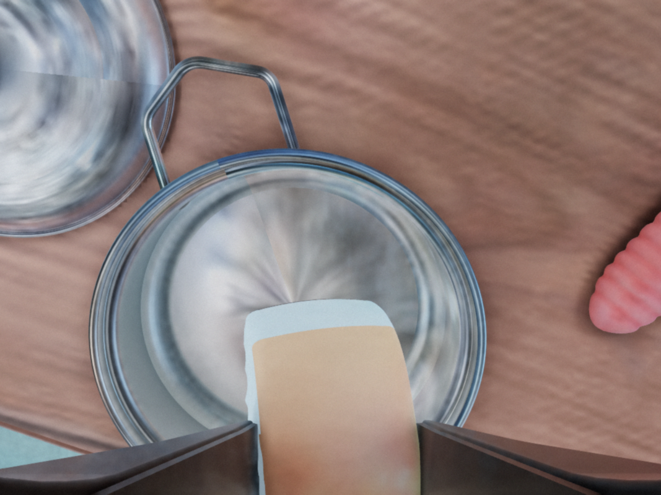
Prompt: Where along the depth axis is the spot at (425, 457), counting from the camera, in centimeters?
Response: 8.9 cm.

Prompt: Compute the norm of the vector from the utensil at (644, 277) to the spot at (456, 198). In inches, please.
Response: 2.2 in.

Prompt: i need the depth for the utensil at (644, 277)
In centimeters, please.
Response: 16.6 cm.

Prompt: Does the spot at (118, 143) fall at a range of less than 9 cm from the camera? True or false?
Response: False.

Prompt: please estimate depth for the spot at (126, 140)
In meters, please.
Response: 0.163 m.

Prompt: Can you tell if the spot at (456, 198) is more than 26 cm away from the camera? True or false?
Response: False.

